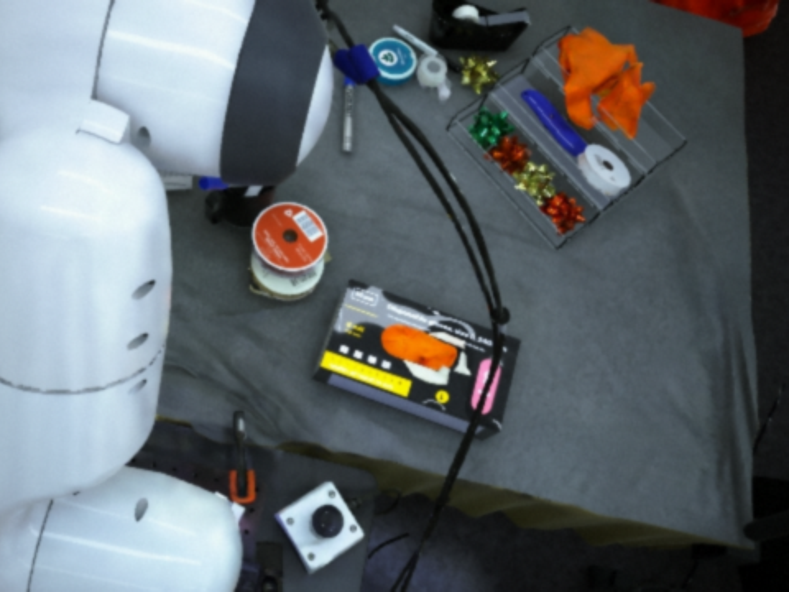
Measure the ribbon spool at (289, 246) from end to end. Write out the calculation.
Real size ≈ 10.3 cm
Opposite edges: (289, 202), (289, 279)
Size in the image = 279 - 202 = 77 px
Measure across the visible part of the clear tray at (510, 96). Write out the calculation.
Real size ≈ 26.3 cm
Opposite edges: (507, 72), (622, 198)
Size in the image = √((622 - 507)² + (198 - 72)²) = 171 px
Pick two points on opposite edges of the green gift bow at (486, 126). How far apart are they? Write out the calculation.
Real size ≈ 6.1 cm
Opposite edges: (473, 138), (506, 111)
Size in the image = √((506 - 473)² + (138 - 111)²) = 43 px
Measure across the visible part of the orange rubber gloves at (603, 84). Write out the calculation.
Real size ≈ 13.1 cm
Opposite edges: (563, 68), (645, 101)
Size in the image = √((645 - 563)² + (101 - 68)²) = 88 px
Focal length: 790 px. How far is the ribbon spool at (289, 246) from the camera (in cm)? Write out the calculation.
Distance = focal length × real size / size in the image = 790 × 10.3 / 77 = 105.7 cm
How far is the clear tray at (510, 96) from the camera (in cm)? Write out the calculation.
Distance = focal length × real size / size in the image = 790 × 26.3 / 171 = 121.5 cm
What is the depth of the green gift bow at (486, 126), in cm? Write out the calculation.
Distance = focal length × real size / size in the image = 790 × 6.1 / 43 = 112.1 cm
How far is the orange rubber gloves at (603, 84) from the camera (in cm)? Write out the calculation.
Distance = focal length × real size / size in the image = 790 × 13.1 / 88 = 117.6 cm
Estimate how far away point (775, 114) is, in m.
2.329
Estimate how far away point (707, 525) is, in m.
1.042
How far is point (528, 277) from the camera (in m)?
1.144
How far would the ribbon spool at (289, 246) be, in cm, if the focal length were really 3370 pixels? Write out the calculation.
Distance = focal length × real size / size in the image = 3370 × 10.3 / 77 = 450.8 cm
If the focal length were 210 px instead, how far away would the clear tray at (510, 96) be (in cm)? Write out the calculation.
Distance = focal length × real size / size in the image = 210 × 26.3 / 171 = 32.3 cm
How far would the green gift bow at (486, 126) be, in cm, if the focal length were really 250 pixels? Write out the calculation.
Distance = focal length × real size / size in the image = 250 × 6.1 / 43 = 35.5 cm
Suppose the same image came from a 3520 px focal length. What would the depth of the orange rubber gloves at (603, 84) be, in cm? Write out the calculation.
Distance = focal length × real size / size in the image = 3520 × 13.1 / 88 = 524.0 cm
